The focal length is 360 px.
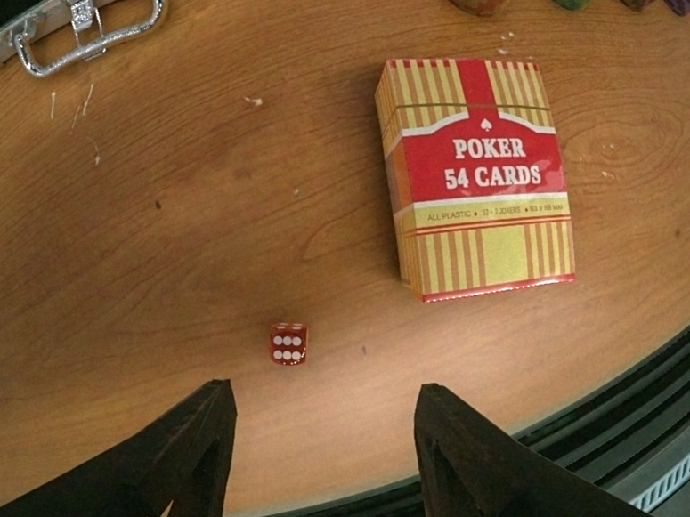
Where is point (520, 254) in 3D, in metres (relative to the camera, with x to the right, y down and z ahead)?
(0.065, -0.002, 0.124)

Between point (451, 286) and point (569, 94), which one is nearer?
point (451, 286)

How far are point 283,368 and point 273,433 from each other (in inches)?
1.41

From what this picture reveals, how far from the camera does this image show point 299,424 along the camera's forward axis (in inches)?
6.46

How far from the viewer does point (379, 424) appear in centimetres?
16.5

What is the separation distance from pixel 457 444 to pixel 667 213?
22.4cm

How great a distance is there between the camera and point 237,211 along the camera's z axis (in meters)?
0.16

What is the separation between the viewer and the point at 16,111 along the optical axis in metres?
0.15

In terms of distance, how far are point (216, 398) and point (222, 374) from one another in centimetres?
9.4

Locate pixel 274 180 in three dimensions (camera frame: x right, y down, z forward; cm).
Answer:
(-3.2, -3.6, 16.2)

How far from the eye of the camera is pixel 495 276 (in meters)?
0.12

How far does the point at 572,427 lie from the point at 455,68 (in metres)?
0.21

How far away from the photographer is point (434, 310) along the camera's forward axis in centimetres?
16.5

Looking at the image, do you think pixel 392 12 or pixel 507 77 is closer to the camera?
pixel 507 77

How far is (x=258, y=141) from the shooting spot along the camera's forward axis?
0.16 meters

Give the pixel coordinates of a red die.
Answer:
[289, 346]

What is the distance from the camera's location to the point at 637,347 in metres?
0.17
